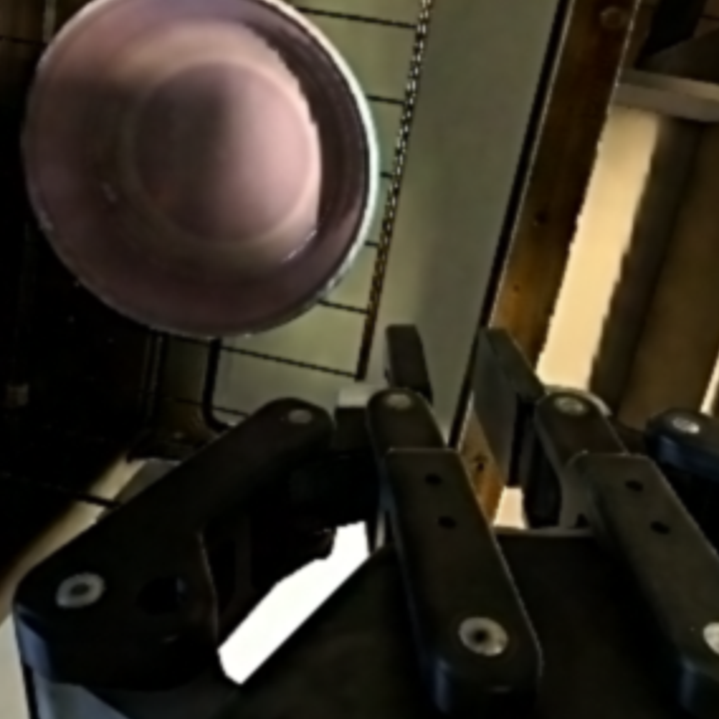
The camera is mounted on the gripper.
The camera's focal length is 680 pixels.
What is the distance between the camera and the pale pink bowl at pixel (264, 148)? (Unit: metres) Answer: Maybe 0.248 m.
Give me the width of the pale pink bowl at pixel (264, 148), please. (Unit: metres) Answer: My estimate is 0.116 m.
camera to the oven wire rack at pixel (396, 181) distance pls
(Unit: metres) Answer: I'd estimate 0.253 m.
What is the distance between the pale pink bowl at pixel (264, 148) and the oven wire rack at pixel (396, 181), measured point to point? (Unit: metres) Answer: About 0.050 m.
